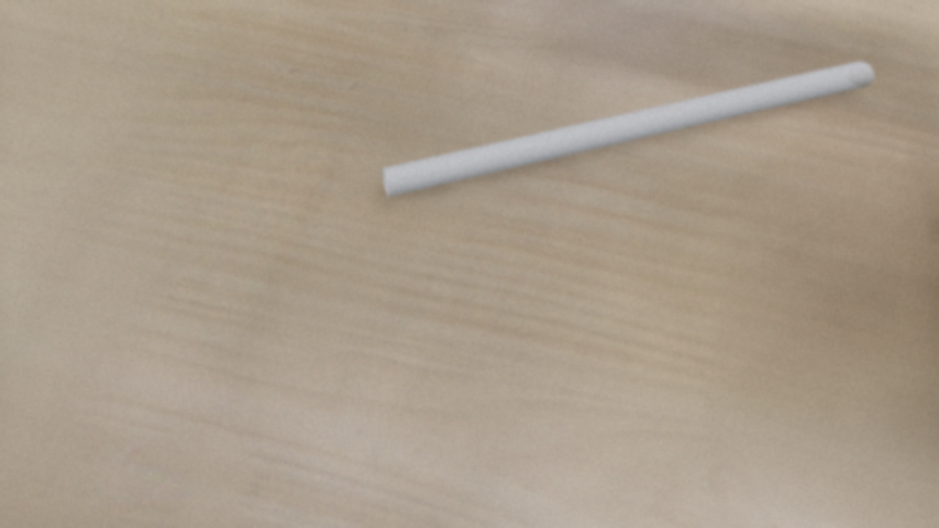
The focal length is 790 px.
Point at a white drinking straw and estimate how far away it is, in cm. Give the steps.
Pixel: (529, 154)
Opposite edges: (383, 183), (872, 70)
Apparent span = √((872 - 383)² + (183 - 70)²) = 502 px
True span ≈ 22.5 cm
Distance from the camera = focal length × true span / apparent span = 790 × 22.5 / 502 = 35.4 cm
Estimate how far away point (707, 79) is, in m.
0.365
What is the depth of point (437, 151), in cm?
34.0
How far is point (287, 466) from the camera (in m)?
0.269
